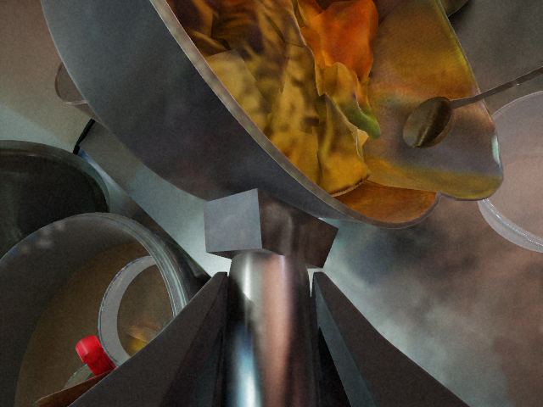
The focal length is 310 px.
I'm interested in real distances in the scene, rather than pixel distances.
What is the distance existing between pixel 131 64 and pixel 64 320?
639mm

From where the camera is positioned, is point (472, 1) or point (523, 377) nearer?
point (523, 377)

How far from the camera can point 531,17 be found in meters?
0.370

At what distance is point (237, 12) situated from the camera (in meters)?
0.149

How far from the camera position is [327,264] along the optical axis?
344 millimetres

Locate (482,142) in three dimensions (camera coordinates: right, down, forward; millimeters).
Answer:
(159, -46, 235)

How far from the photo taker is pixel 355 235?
345 mm

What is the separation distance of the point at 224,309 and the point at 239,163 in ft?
0.129

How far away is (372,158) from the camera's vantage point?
0.214m

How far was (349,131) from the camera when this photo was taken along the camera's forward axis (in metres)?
0.171

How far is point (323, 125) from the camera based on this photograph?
6.44 inches

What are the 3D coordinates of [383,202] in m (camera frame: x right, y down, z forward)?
(0.053, -0.001, 0.147)

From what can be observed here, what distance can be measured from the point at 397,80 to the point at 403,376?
227mm

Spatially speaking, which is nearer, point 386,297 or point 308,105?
point 308,105

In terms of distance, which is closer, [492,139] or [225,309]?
[225,309]

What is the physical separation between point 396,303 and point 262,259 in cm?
26.8

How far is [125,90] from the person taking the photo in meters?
0.085
